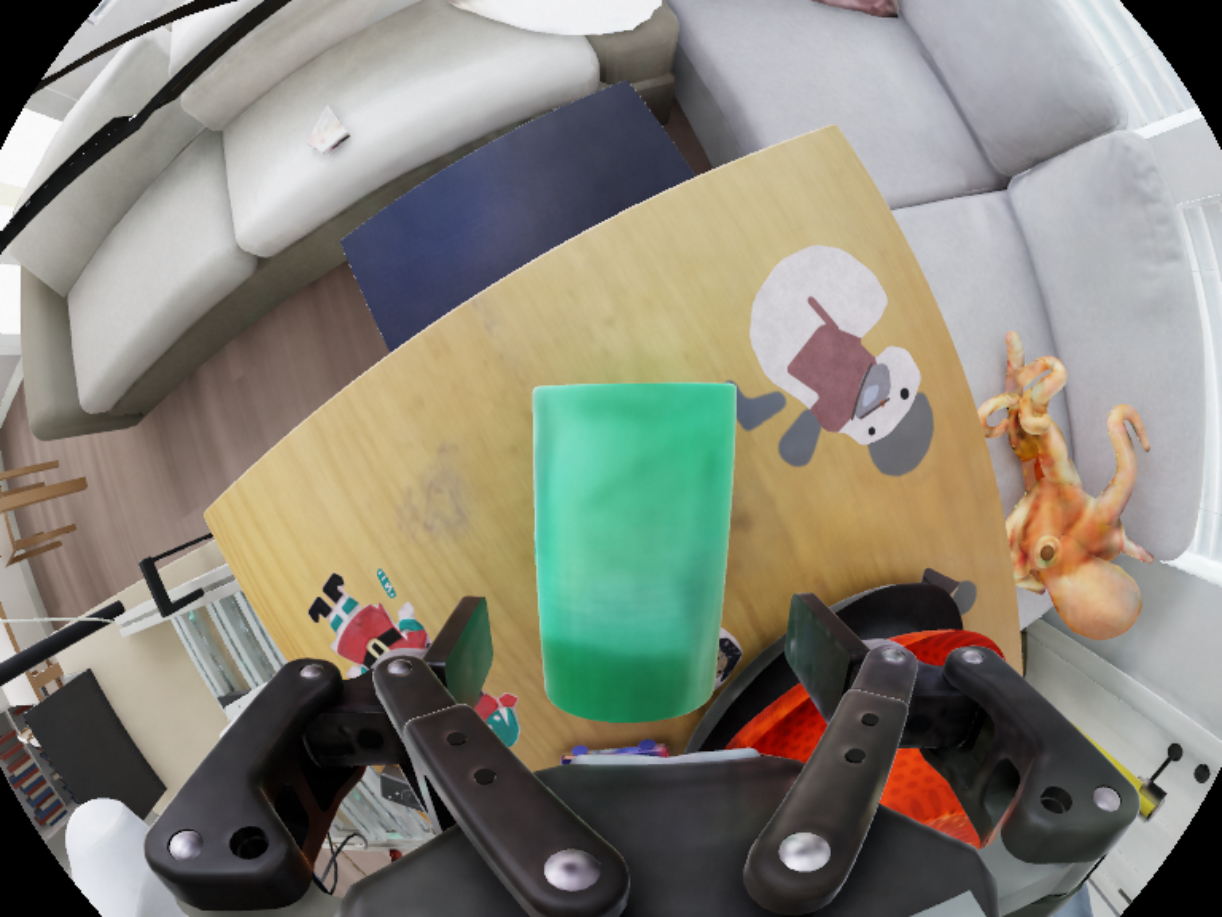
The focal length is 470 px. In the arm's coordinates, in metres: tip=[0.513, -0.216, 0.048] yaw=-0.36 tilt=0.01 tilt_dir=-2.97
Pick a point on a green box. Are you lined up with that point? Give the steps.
Green box: pixel (662, 500)
Going straight down, the gripper lands at: (636, 577)
Gap right in the picture ≈ 0.009 m
Gap up in the picture ≈ 0.028 m
Picture right, in the arm's axes = (cos(yaw), sin(yaw)) = (cos(-0.36), sin(-0.36)) = (0.936, -0.352)
Picture up, in the arm's axes = (-sin(yaw), cos(yaw)) = (0.352, 0.936)
Move = gap right × picture right + gap up × picture up = 0.009 × (0.936, -0.352) + 0.028 × (0.352, 0.936) = (0.018, 0.023) m
Target = tip + move = (0.513, -0.216) + (0.018, 0.023) = (0.531, -0.193) m
Distance to move = √(0.018² + 0.023²) = 0.029 m
Lined up (within 0.02 m)? 0.029 ≥ 0.02, so no
